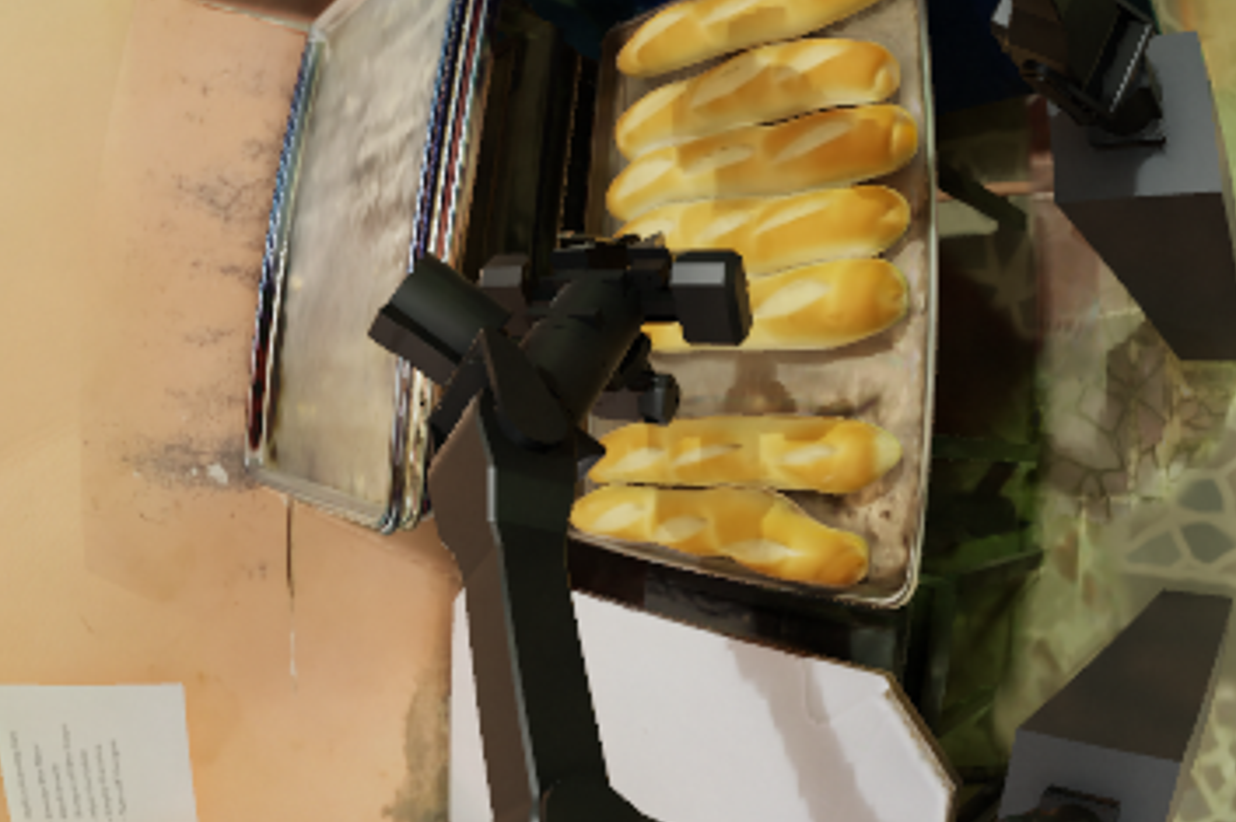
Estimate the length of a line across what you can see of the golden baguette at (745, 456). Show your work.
True size ≈ 6.3 cm
Endpoints: (745, 416), (745, 485)
Apparent size = 485 - 416 = 69 px
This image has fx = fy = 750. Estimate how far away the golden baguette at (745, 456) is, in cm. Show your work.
Distance = focal length × true size / apparent size = 750 × 6.3 / 69 = 68.5 cm
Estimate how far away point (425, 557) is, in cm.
112.3
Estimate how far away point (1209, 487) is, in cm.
110.1
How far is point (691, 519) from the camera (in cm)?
72.6
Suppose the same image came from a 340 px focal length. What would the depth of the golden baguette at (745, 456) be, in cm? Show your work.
Distance = focal length × true size / apparent size = 340 × 6.3 / 69 = 31.0 cm
